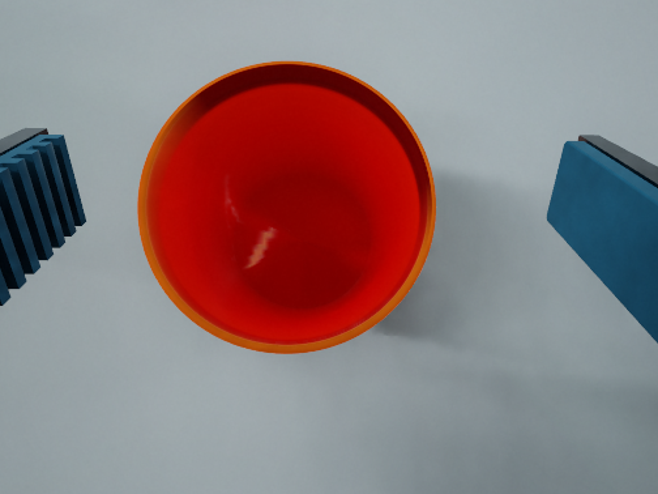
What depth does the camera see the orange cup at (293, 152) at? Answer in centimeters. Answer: 16.4 centimeters
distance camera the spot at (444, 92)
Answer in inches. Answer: 7.7 inches
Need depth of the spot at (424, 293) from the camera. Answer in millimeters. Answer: 187 millimeters
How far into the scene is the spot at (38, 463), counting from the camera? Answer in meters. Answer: 0.179 meters
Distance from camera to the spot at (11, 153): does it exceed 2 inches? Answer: Yep
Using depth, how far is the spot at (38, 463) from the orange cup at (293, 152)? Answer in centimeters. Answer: 14.5 centimeters
